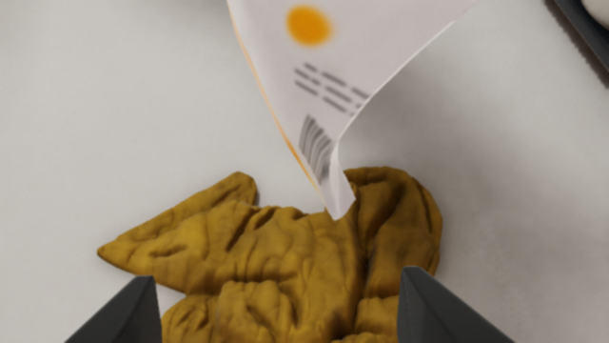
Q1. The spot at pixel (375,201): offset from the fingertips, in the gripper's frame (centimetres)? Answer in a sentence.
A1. The hand-frame displacement from the fingertips to the spot at pixel (375,201) is 5.1 centimetres right, 11.4 centimetres down and 19.8 centimetres forward.

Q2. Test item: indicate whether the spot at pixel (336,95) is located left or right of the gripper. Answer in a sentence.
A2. The spot at pixel (336,95) is positioned to the gripper's right.

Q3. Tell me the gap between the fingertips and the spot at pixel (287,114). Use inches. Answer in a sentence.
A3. The spot at pixel (287,114) lies roughly 2.9 inches from the fingertips.

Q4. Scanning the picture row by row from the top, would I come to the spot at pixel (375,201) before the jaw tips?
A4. Yes.

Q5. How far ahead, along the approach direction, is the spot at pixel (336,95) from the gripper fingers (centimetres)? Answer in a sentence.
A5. The remaining forward travel before the fingers are even with the spot at pixel (336,95) is 5.5 centimetres.

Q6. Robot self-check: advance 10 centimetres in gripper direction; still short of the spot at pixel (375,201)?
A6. Yes.

